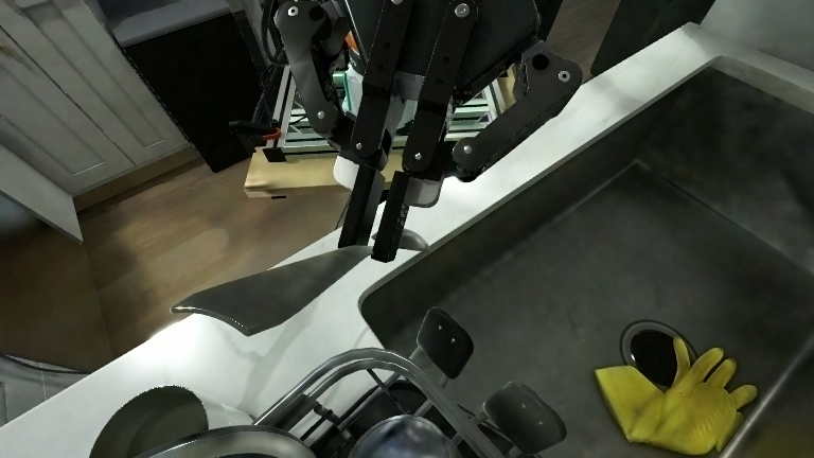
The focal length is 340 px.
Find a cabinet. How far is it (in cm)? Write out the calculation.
Position in the image: (31, 112)
Endpoints: (11, 151), (68, 95)
Size in the image = √((68 − 11)² + (151 − 95)²) = 80 px
Real size ≈ 29.3 cm
Distance from the camera = focal length × real size / size in the image = 340 × 29.3 / 80 = 124.5 cm
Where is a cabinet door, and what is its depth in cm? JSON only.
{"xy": [127, 105], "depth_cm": 137.2}
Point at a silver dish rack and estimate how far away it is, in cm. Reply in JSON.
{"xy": [437, 327], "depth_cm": 20.3}
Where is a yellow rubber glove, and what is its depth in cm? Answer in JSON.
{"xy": [697, 420], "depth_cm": 47.9}
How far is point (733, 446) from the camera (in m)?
0.472
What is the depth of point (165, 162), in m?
1.714
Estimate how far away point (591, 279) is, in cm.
61.4
